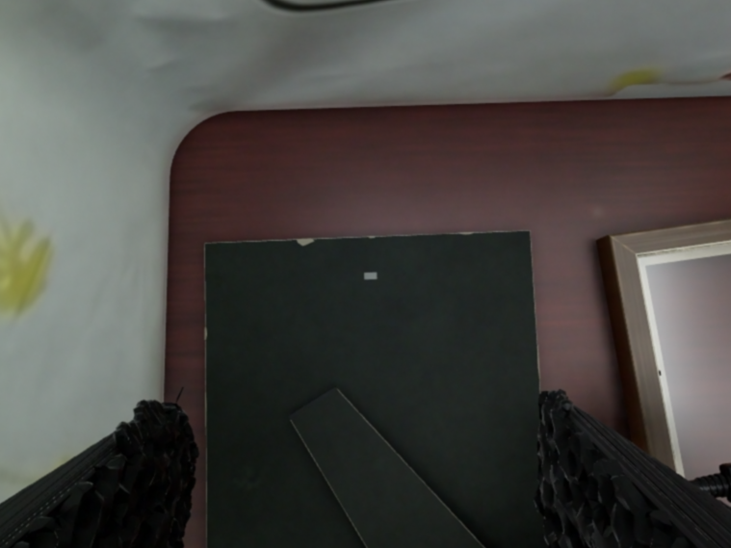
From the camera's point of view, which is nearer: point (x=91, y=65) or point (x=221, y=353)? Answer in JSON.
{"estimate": "point (x=91, y=65)"}
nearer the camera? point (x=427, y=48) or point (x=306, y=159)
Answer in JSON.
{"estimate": "point (x=427, y=48)"}
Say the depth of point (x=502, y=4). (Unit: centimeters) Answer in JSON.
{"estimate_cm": 27.1}
